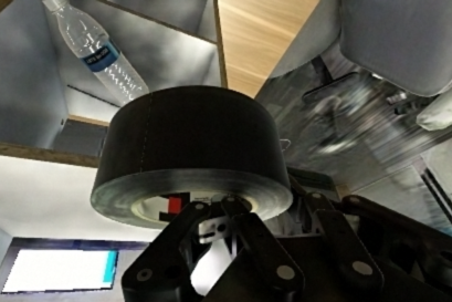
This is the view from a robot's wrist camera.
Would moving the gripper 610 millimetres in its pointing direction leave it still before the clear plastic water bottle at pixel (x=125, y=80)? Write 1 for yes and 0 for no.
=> 0
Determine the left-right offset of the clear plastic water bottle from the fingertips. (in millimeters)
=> Left: 195 millimetres.
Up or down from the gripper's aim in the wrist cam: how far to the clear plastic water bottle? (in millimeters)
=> Up: 85 millimetres.
